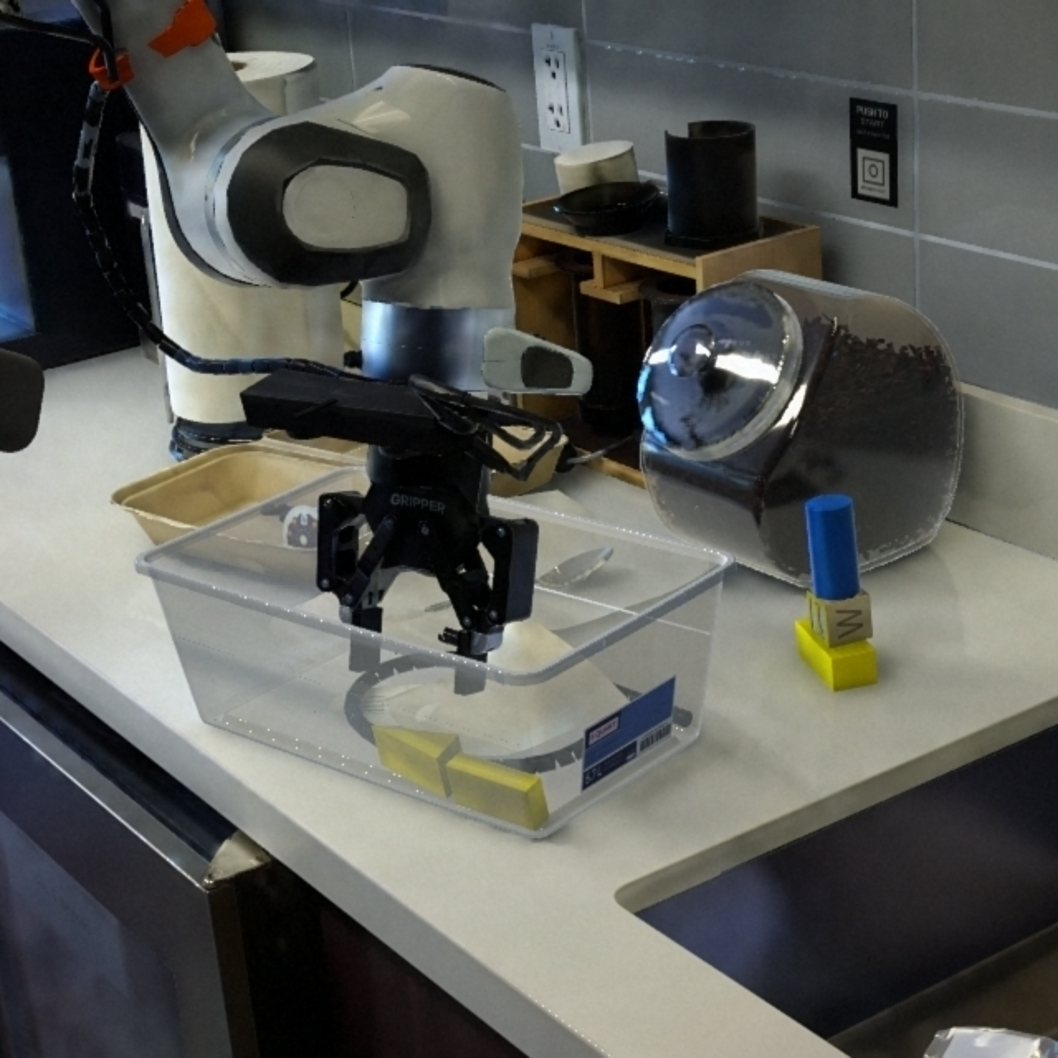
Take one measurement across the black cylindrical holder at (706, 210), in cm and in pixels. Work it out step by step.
Real size ~ 6.6 cm
Opposite edges: (668, 185), (757, 185)
Apparent size = 757 - 668 = 89 px
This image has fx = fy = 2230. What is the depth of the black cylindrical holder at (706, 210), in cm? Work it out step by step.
Distance from the camera = focal length * real size / apparent size = 2230 * 6.6 / 89 = 165.4 cm
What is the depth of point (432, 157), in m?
1.214
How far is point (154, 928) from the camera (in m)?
1.411
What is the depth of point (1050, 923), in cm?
141.5
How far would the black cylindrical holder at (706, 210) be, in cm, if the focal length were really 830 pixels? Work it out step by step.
Distance from the camera = focal length * real size / apparent size = 830 * 6.6 / 89 = 61.6 cm
